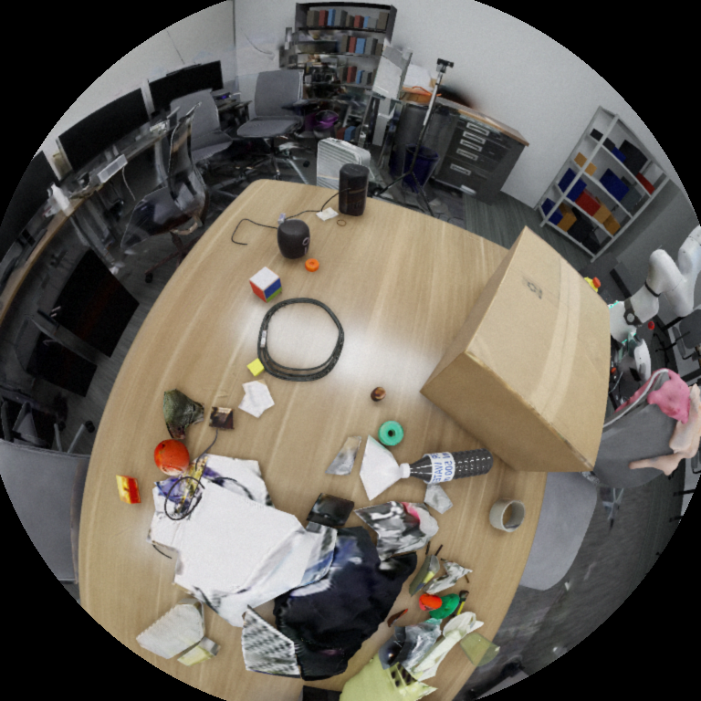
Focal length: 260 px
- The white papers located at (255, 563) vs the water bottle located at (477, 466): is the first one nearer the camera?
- Yes
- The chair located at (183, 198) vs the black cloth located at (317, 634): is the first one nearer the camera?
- No
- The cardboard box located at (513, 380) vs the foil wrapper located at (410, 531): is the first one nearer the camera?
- Yes
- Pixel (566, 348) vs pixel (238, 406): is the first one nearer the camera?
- Yes
